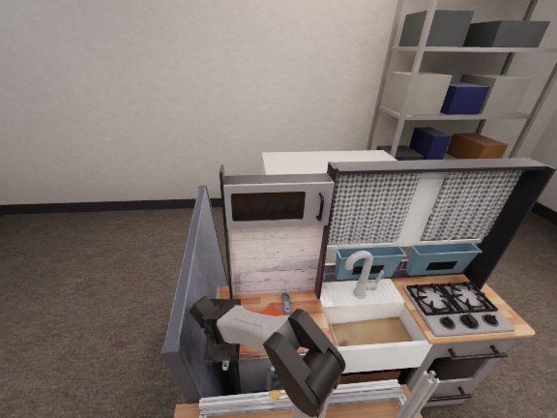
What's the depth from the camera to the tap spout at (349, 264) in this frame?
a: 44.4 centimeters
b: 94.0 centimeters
b: 94.0 centimeters
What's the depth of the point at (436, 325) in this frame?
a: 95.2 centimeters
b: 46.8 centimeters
a: 95.2 centimeters
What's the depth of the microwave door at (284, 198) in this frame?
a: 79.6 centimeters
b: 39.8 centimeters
a: 79.6 centimeters
